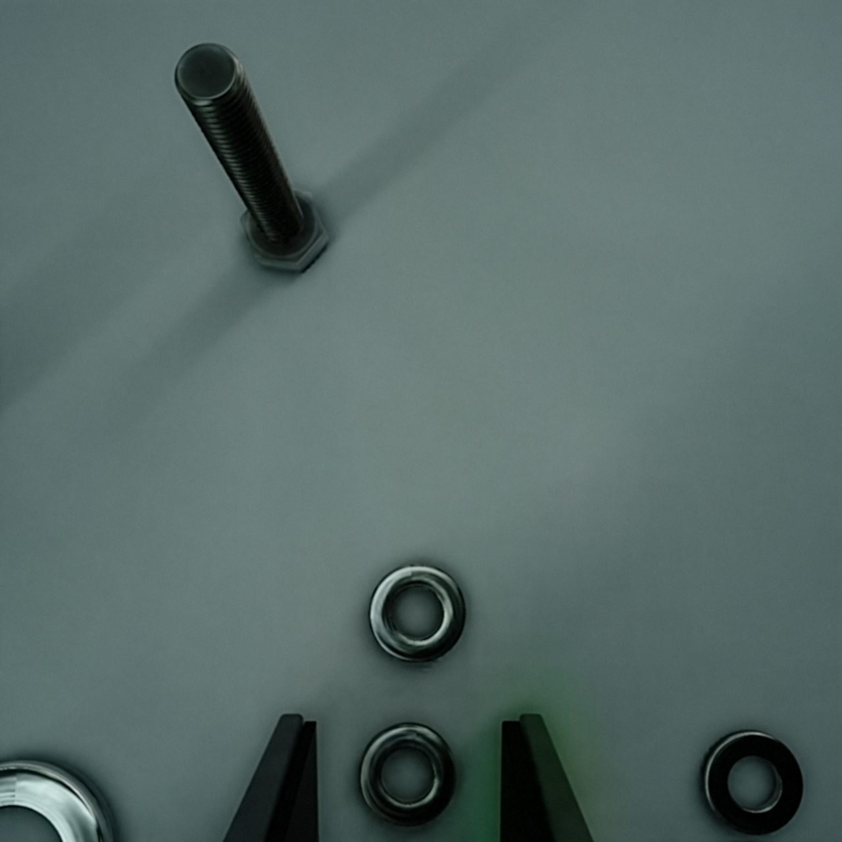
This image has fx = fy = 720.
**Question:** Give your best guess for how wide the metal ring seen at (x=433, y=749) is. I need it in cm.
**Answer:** 1.9 cm

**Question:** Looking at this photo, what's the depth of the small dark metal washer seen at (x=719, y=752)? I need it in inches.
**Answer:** 5.7 in

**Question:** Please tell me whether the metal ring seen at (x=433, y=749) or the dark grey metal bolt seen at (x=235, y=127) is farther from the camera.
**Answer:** The metal ring

